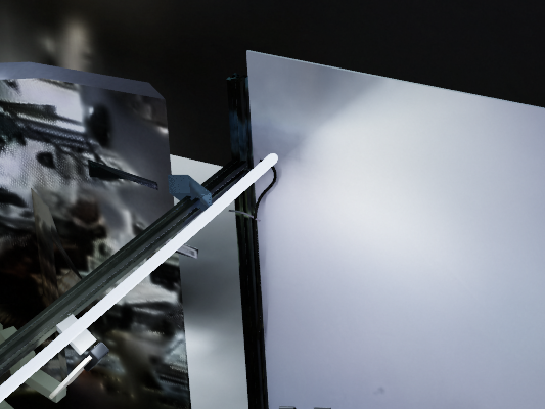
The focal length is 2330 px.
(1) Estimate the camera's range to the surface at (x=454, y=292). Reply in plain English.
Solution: I'd estimate 4.25 meters.
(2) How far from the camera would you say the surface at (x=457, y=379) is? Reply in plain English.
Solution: Close to 4.34 meters.
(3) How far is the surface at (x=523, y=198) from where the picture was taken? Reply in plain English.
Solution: The depth is 4.08 meters.
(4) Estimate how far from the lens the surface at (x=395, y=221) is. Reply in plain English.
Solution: 4.25 meters from the camera.
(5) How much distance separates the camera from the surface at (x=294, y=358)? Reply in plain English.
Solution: Close to 4.53 meters.
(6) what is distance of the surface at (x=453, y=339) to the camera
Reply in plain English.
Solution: That's 4.30 meters.
